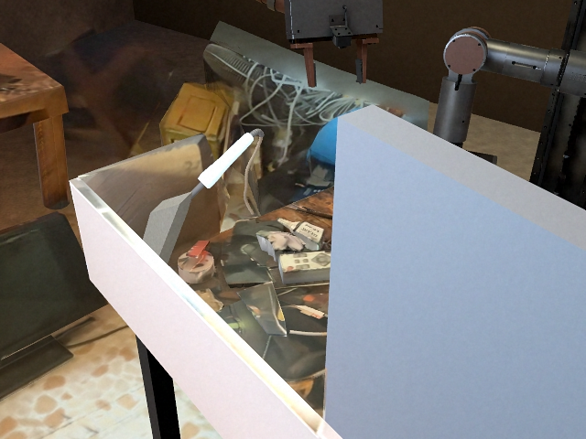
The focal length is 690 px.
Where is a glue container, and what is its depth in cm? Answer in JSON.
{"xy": [306, 230], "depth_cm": 105.5}
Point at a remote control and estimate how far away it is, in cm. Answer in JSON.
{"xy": [320, 262], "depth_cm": 98.9}
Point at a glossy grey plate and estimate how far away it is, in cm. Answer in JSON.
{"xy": [263, 295], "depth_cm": 92.7}
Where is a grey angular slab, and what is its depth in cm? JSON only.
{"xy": [166, 216], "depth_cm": 93.4}
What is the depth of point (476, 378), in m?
0.407
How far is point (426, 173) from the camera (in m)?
0.380
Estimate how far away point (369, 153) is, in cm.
41.3
